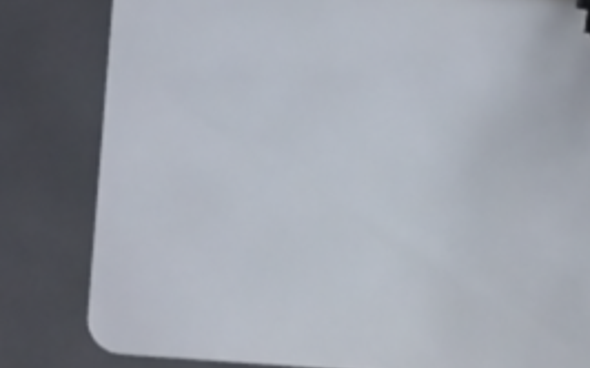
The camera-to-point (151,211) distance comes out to 4.22 meters.
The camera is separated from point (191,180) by 4.23 meters.
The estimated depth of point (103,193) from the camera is 4.23 meters.
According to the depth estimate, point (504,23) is 4.22 meters from the camera.
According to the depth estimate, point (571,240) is 4.20 meters from the camera.
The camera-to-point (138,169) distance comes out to 4.23 meters.
